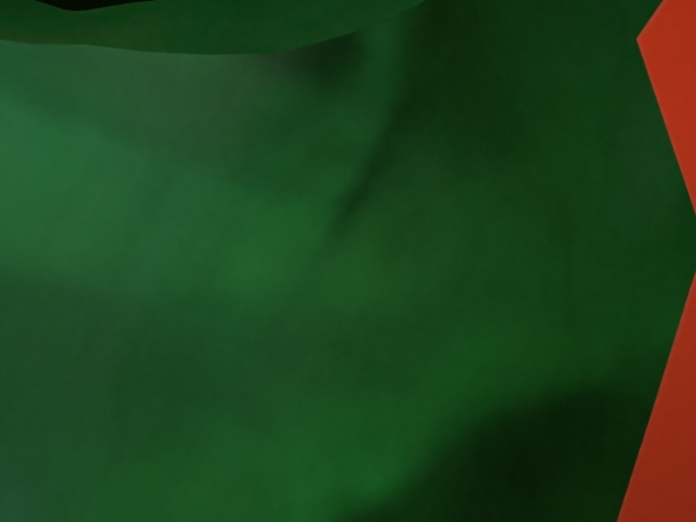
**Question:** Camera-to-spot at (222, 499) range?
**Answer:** About 19.5 inches.

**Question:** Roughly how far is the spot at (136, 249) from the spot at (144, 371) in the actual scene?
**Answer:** About 1.0 inches.

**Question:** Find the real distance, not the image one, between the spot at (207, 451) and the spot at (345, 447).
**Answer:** About 1.1 inches.

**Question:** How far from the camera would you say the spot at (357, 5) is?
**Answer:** About 18.9 inches.

